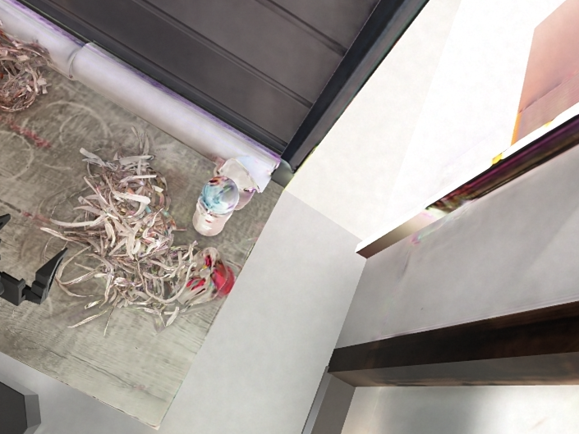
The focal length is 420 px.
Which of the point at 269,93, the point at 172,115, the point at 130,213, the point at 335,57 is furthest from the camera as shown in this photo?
the point at 172,115

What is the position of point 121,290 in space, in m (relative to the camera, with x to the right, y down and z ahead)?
(-0.335, 0.145, 0.834)

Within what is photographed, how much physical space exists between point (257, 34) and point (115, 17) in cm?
33.4

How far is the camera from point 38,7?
94.1 cm

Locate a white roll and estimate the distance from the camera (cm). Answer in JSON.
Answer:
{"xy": [190, 121], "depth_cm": 95.1}

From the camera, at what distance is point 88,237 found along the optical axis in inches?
33.66

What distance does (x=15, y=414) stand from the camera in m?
1.155

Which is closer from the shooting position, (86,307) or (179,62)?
(86,307)

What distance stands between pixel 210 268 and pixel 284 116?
363mm

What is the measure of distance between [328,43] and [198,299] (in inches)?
21.73

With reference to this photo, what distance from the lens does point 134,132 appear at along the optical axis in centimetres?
95.9

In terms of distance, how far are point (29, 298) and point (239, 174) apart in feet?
1.503

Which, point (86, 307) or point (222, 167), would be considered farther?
point (222, 167)

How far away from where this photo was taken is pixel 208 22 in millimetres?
777

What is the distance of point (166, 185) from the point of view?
3.164ft

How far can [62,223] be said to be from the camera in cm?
83.5

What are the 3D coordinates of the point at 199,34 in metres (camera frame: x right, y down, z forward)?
(-0.174, -0.353, 0.810)

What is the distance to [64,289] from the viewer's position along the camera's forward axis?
0.823 metres
